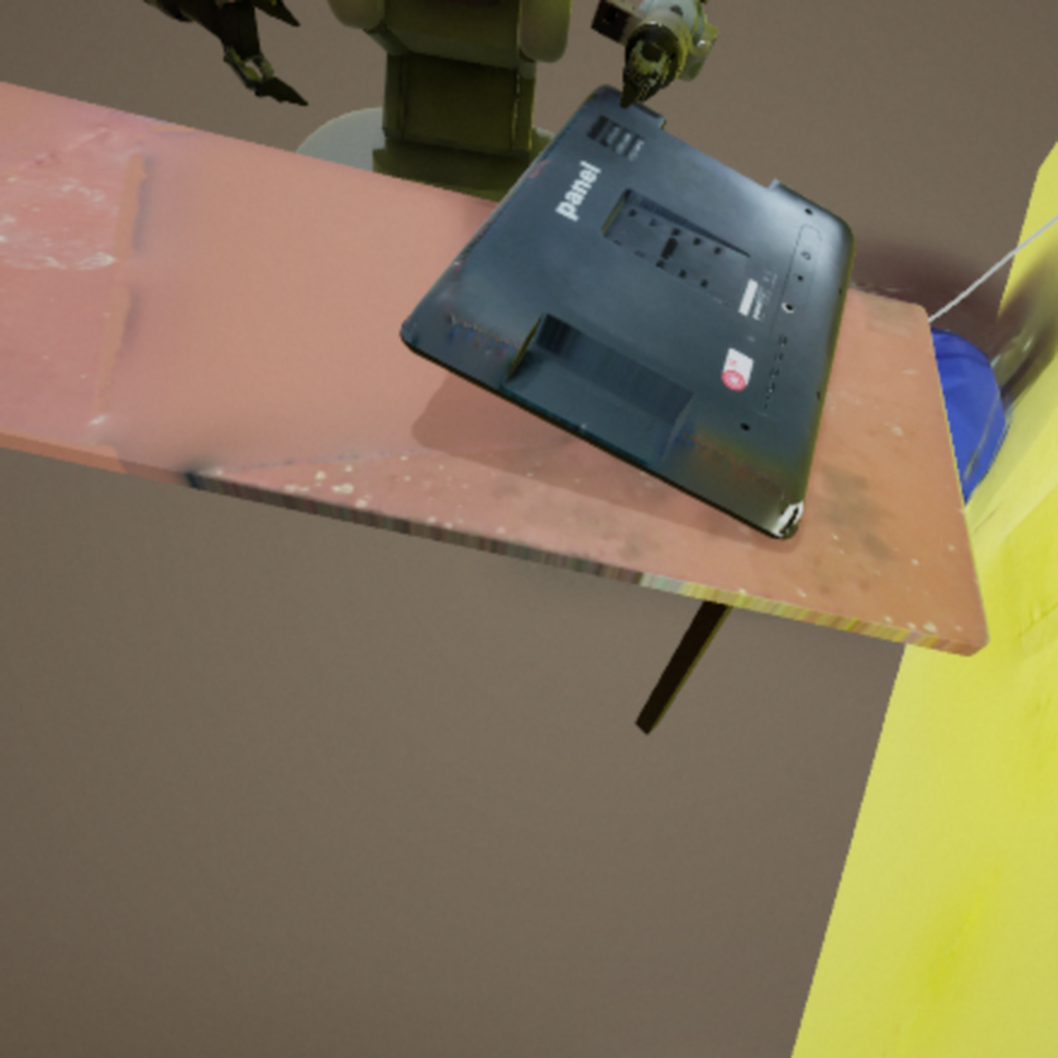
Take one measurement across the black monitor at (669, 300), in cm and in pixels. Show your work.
Physical size ~ 33.0 cm
Opposite edges: (493, 209), (829, 383)
Apparent size = sqrt((829 - 493)**2 + (383 - 209)**2) = 378 px
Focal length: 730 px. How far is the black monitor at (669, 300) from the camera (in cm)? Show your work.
Depth = focal length * physical size / apparent size = 730 * 33.0 / 378 = 63.7 cm
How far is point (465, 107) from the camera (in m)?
1.046
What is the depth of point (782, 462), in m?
0.582
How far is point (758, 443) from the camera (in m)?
0.583
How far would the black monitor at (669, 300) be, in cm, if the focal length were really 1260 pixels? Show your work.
Depth = focal length * physical size / apparent size = 1260 * 33.0 / 378 = 110.0 cm
